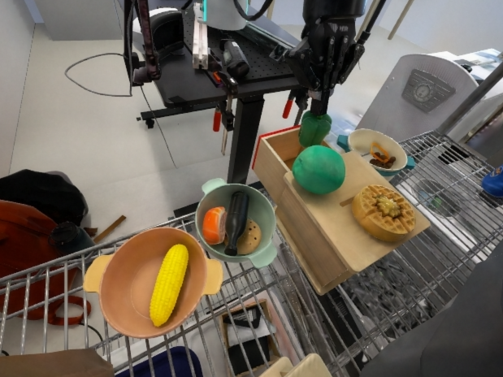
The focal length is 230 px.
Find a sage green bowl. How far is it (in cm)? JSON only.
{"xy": [266, 223], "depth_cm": 36.7}
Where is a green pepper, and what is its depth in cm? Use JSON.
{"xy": [317, 124], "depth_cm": 34.8}
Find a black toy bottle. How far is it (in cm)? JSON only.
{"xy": [236, 209], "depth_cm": 34.2}
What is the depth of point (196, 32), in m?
0.683
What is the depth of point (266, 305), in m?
0.620
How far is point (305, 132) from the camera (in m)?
0.361
